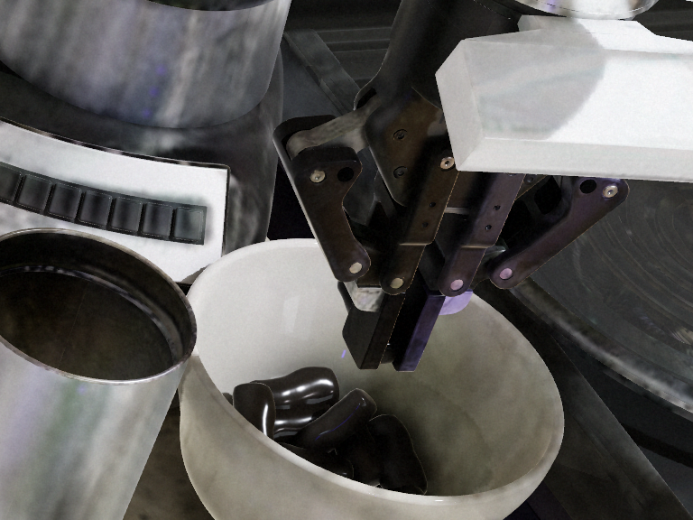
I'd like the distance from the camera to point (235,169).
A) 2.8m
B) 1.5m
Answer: B) 1.5m
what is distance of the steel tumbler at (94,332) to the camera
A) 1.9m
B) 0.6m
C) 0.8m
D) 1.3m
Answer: D) 1.3m
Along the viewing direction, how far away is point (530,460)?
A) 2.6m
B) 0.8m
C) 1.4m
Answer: C) 1.4m
